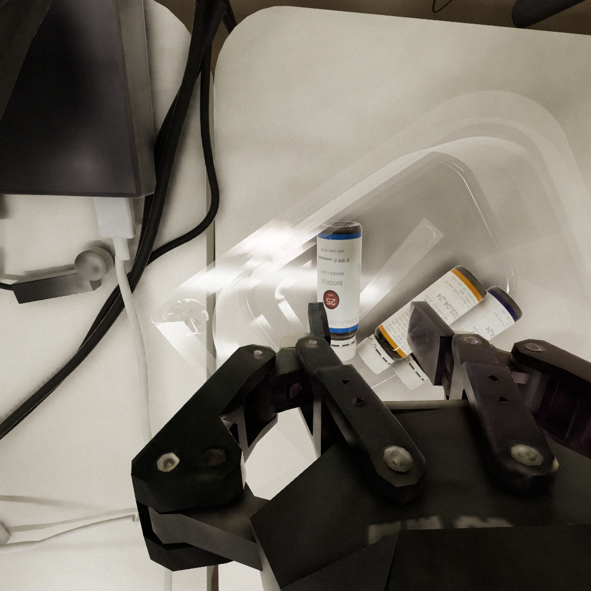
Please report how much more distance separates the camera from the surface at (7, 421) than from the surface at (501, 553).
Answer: 19.6cm
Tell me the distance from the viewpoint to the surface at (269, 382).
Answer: 11.8cm
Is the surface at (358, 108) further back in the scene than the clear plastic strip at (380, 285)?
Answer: no
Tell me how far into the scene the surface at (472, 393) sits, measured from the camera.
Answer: 9.5cm
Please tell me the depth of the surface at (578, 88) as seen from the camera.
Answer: 19.0cm
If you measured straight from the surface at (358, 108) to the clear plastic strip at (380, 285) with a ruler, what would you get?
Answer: 9.8cm
